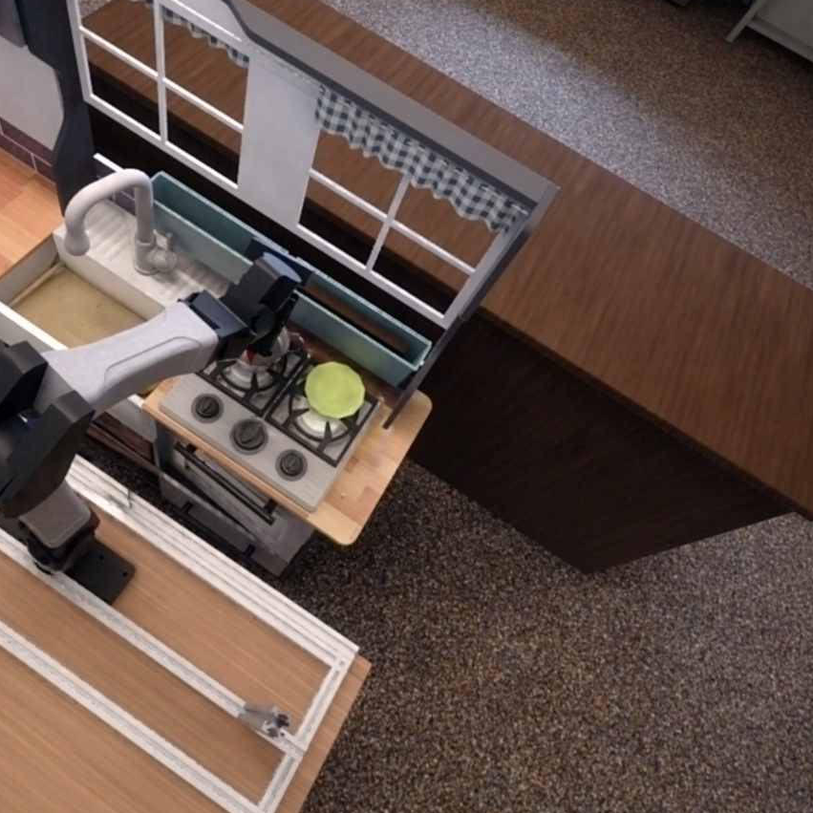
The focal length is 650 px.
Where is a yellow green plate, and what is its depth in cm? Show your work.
Position in the image: (334, 389)
Edge pixels: (312, 371), (357, 409)
Apparent span = √((357 − 312)² + (409 − 371)²) = 59 px
True span ≈ 9.5 cm
Distance from the camera = focal length × true span / apparent span = 650 × 9.5 / 59 = 104.7 cm
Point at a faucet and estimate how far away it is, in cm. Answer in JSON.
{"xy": [76, 228], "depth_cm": 89.5}
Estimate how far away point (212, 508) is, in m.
1.285
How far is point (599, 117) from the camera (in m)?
2.461
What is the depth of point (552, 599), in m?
1.524
